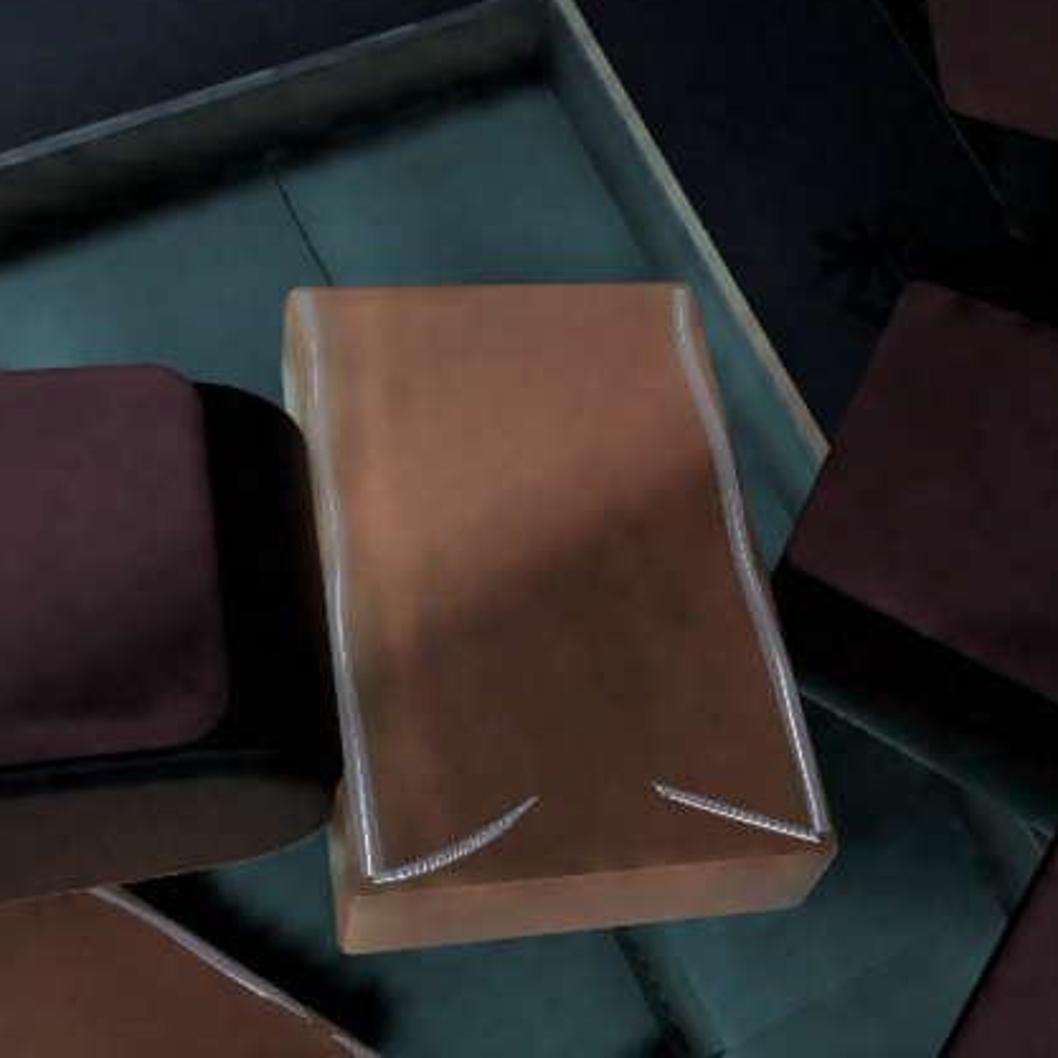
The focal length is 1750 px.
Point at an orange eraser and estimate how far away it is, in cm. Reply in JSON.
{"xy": [501, 780], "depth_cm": 9.6}
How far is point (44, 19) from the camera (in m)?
0.170
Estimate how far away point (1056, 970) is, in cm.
7.0
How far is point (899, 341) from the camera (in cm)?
10.4
